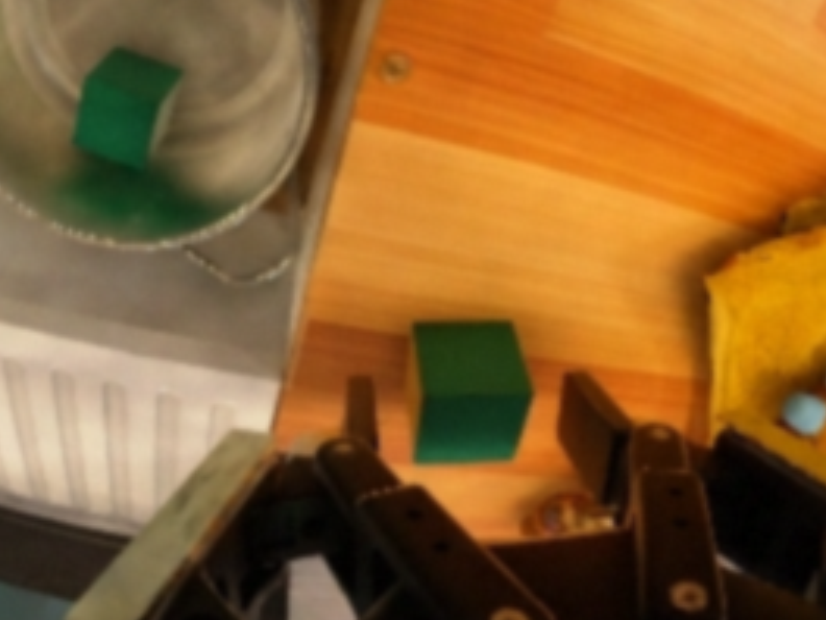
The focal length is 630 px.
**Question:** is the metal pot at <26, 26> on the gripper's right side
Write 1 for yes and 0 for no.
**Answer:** 0

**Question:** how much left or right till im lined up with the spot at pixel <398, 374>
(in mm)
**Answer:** left by 18 mm

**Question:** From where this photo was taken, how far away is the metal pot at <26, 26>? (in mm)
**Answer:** roughly 198 mm

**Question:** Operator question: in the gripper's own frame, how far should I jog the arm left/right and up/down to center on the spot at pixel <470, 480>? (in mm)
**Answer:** right by 11 mm and down by 56 mm

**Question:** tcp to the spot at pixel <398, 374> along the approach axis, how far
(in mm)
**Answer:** roughly 19 mm

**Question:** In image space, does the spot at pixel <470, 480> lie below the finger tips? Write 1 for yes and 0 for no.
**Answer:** 1

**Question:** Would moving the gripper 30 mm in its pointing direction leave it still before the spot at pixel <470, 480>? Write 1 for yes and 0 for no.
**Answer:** 1

